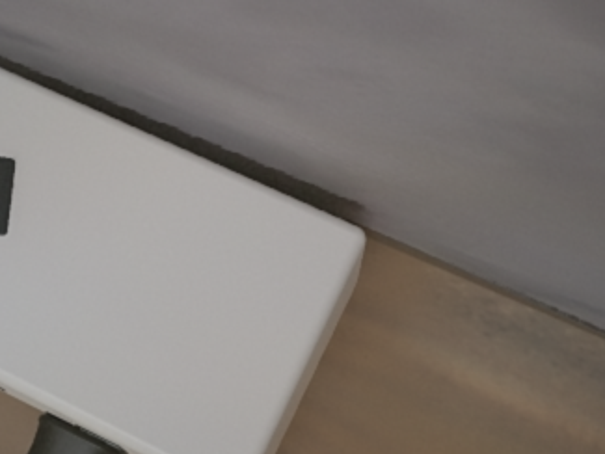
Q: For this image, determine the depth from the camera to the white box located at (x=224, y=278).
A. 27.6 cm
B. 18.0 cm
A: A.
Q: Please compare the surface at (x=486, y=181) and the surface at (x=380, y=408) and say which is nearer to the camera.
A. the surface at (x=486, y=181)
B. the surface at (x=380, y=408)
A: A.
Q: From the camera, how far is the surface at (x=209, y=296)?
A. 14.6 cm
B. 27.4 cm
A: B.
